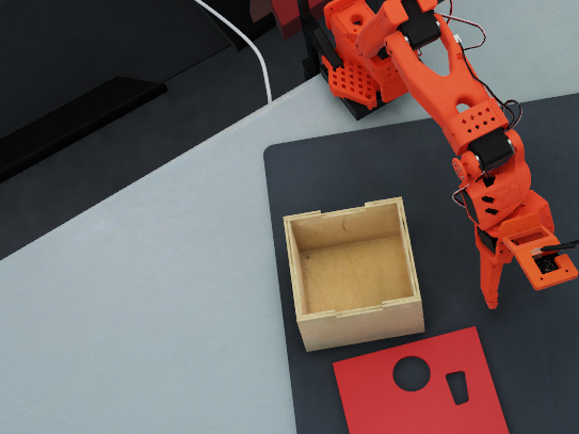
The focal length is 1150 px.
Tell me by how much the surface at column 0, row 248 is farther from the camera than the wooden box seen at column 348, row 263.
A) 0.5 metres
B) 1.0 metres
B) 1.0 metres

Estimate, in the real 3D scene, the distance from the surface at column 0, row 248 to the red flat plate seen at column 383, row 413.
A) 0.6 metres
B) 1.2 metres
B) 1.2 metres

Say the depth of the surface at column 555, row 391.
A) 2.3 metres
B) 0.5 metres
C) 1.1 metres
C) 1.1 metres

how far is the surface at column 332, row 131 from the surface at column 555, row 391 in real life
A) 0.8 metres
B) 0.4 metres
B) 0.4 metres

